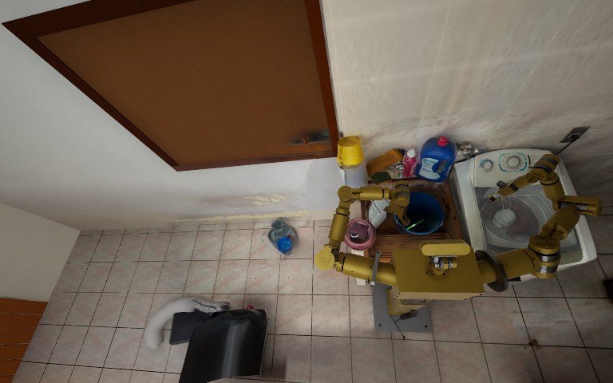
Q1. What depth does the camera see the black boxy container at 230,344 at?
A1. 1.95 meters

Q2. What depth does the camera see the large blue detergent jug at 425,167 at?
A2. 1.57 meters

Q3. What depth does the camera see the large worn yellow sponge at 395,154 at?
A3. 1.56 meters

Q4. What depth does the camera see the pink plastic bowl at 373,232 at?
A4. 1.54 meters

Q5. What depth does the camera see the yellow container at 350,149 at?
A5. 1.44 meters

Q6. What depth does the camera see the spot at pixel 245,24 at?
A6. 0.99 meters

Q7. Estimate how far from the lens the curved white tube at 202,310 is.
A7. 2.42 meters

